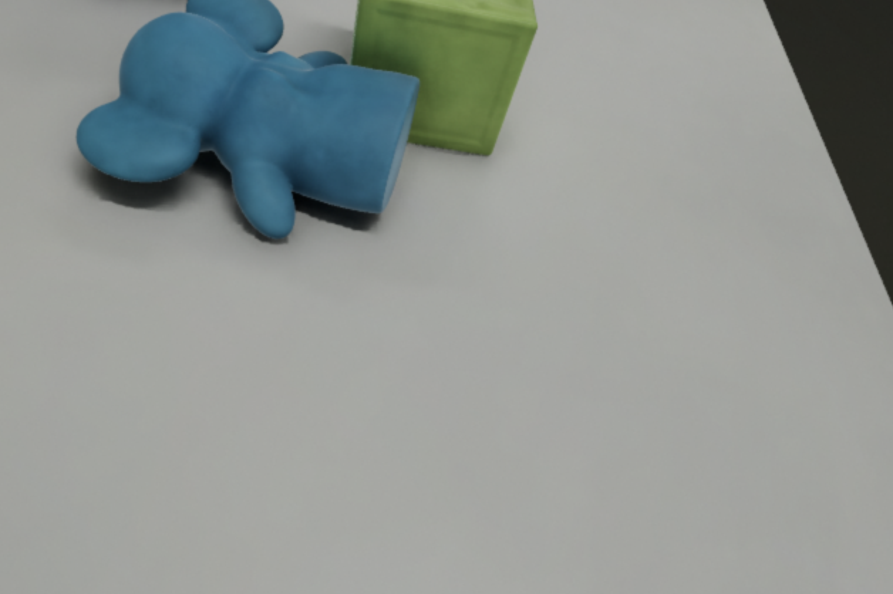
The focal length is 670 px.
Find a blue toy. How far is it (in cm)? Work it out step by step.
Position in the image: (232, 78)
Endpoints: (120, 59), (400, 167)
Size in pixels = sqrt((400 - 120)^2 + (167 - 59)^2) = 300 px
True size ≈ 8.4 cm
Depth = focal length * true size / size in pixels = 670 * 8.4 / 300 = 18.8 cm
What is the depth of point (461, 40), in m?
0.205
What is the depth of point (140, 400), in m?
0.161
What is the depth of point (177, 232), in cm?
19.3
